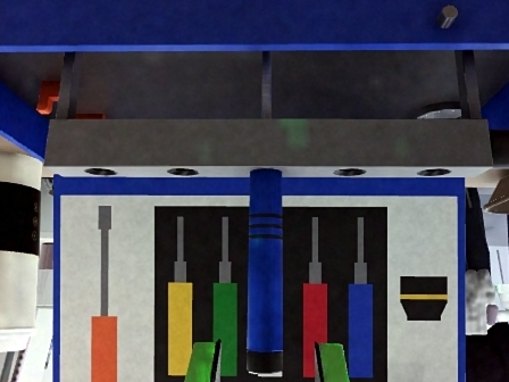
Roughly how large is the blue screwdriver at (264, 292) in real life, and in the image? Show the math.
Actual size ≈ 7.4 cm
Opposite edges: (264, 168), (264, 374)
Size in pixels = 374 - 168 = 206 px
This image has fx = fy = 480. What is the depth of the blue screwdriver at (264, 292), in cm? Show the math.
Depth = focal length · actual size / size in pixels = 480 · 7.4 / 206 = 17.2 cm
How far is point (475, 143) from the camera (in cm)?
18.7
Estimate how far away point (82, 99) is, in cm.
31.1
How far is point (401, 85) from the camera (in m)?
0.289
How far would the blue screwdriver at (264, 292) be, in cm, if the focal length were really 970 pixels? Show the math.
Depth = focal length · actual size / size in pixels = 970 · 7.4 / 206 = 34.8 cm
